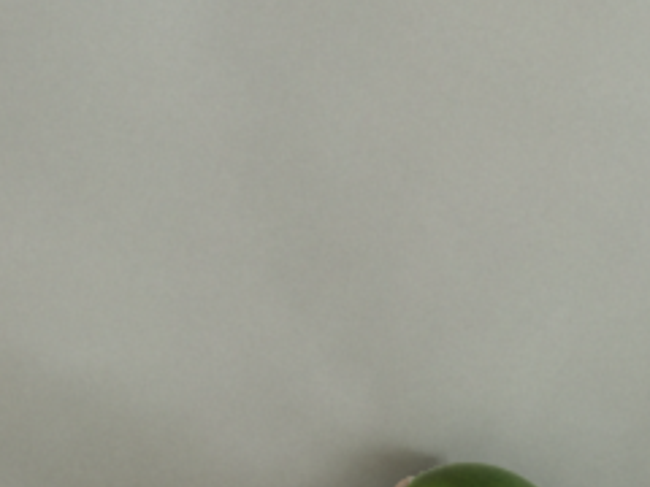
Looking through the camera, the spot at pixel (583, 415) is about 18.2 cm away.
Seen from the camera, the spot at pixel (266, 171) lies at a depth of 20.1 cm.
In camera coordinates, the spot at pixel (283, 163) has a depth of 20.1 cm.
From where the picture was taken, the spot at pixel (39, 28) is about 21.4 cm away.
